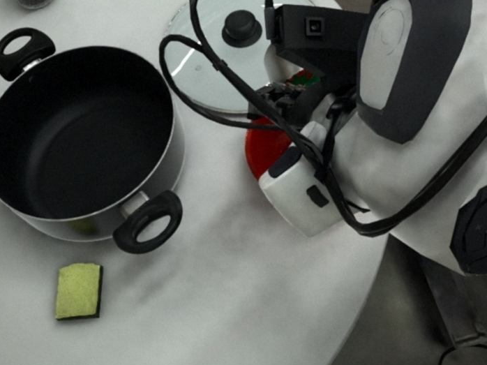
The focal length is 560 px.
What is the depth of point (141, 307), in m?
0.652
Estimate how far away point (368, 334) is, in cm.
128.3
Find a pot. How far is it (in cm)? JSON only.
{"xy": [104, 137], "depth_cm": 78.1}
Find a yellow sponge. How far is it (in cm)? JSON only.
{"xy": [88, 287], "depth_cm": 64.9}
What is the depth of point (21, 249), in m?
0.713
